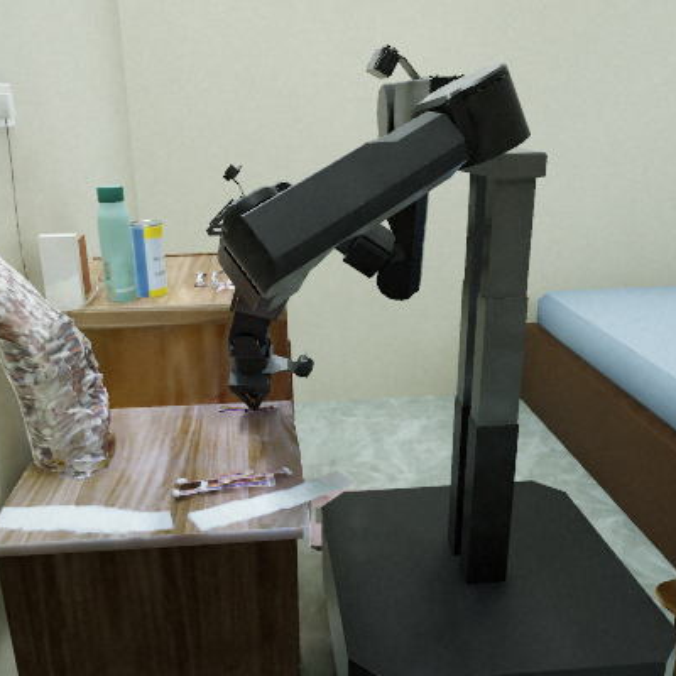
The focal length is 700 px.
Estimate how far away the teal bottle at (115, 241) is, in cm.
123.4
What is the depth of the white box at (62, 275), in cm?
122.0
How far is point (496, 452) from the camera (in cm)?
130.4
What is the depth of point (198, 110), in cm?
244.5
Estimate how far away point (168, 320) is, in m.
1.24
